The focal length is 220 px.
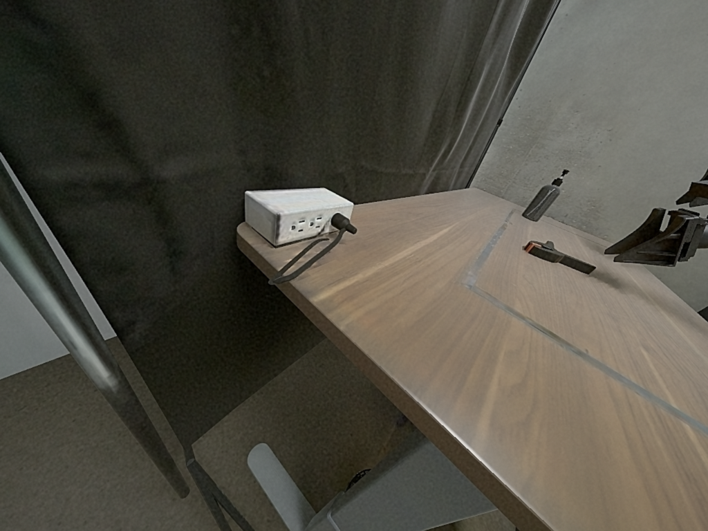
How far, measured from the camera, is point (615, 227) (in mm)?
1053

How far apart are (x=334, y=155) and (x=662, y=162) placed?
1473mm

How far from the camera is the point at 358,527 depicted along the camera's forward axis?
361mm

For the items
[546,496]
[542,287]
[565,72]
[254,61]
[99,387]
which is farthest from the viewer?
[565,72]

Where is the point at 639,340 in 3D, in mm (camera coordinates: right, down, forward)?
(445, 117, 342)

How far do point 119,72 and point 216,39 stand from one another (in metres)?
0.08

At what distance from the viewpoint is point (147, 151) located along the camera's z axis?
0.18m

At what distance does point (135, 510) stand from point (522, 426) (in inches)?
39.99

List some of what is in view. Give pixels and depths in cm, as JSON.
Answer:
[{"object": "soap dispenser", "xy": [541, 205], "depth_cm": 91.7}, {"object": "white power outlet box", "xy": [289, 220], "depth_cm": 26.3}, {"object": "big clip", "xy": [537, 249], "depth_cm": 53.7}]

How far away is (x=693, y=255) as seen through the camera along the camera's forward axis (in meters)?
0.43

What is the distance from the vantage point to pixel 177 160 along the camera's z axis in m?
0.20

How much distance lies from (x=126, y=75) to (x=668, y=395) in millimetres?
602

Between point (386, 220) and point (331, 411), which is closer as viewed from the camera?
point (386, 220)

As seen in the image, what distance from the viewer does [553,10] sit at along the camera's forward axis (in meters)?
0.93

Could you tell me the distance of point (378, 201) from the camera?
22.01 inches

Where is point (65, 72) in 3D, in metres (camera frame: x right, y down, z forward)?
(-0.173, -0.116, 0.131)

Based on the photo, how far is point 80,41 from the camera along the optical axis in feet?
0.43
